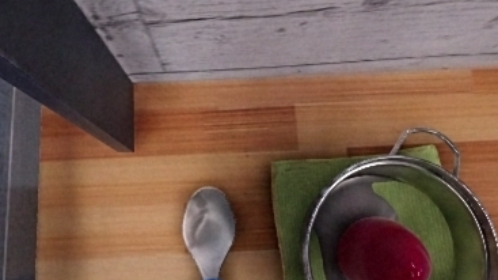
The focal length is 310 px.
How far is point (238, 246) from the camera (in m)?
0.189
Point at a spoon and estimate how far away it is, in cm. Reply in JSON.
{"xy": [212, 210], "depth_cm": 18.8}
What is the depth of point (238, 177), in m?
0.195
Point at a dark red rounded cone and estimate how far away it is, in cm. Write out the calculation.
Pixel: (390, 249)
Endpoints: (336, 256), (429, 256)
Apparent size = 429 - 336 = 93 px
True size ~ 4.6 cm
Distance from the camera = focal length * true size / apparent size = 310 * 4.6 / 93 = 15.3 cm
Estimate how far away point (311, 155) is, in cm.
19.8
